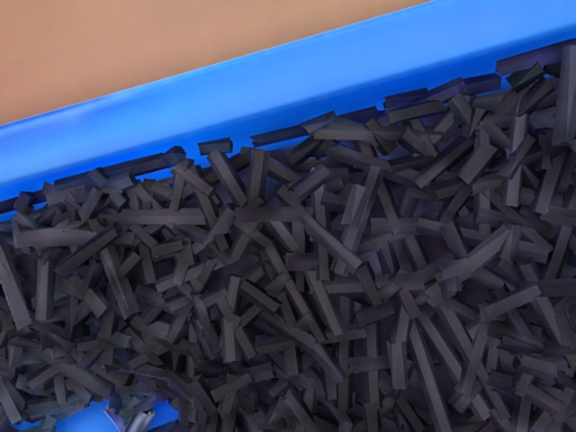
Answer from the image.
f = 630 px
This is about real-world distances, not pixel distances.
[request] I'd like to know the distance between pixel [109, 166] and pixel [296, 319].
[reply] It comes to 4.1 centimeters.
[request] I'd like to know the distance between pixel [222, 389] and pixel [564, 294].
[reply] It comes to 5.6 centimeters.
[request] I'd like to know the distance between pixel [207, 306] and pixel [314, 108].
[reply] It comes to 3.8 centimeters.
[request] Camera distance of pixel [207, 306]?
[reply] Approximately 10.6 centimeters.
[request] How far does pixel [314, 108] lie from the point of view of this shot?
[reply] 10.3 centimeters or so.
